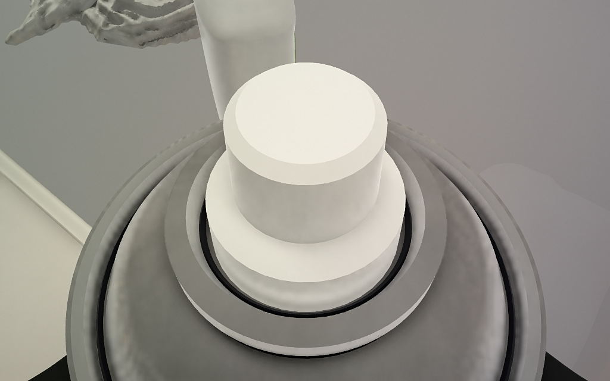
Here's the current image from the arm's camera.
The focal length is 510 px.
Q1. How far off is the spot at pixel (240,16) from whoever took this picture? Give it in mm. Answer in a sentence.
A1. Measured from the camera, the spot at pixel (240,16) is 248 millimetres away.

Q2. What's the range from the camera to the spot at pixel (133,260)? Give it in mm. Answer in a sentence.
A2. The spot at pixel (133,260) is at a depth of 62 millimetres.

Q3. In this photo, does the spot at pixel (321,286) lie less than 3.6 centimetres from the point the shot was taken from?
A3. nope

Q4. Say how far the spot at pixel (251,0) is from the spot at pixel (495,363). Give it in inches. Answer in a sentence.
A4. distance from the spot at pixel (251,0) to the spot at pixel (495,363) is roughly 8.9 inches

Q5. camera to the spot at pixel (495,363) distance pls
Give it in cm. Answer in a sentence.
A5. The spot at pixel (495,363) has a depth from the camera of 6.2 centimetres.

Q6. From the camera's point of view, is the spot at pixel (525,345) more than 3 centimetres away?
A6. yep

